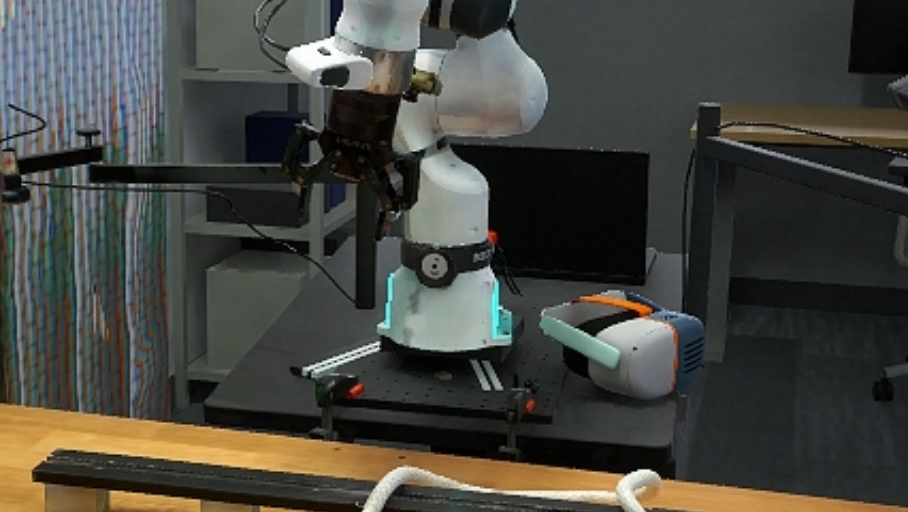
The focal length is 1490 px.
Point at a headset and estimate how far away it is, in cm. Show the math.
Location: (612, 359)
Edge pixels: (543, 310), (699, 373)
Apparent size = √((699 - 543)² + (373 - 310)²) = 168 px
True size ≈ 22.1 cm
Distance from the camera = focal length × true size / apparent size = 1490 × 22.1 / 168 = 196.0 cm
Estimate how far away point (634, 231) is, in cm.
252.0
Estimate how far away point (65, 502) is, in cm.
155.5
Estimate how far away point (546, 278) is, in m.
2.607
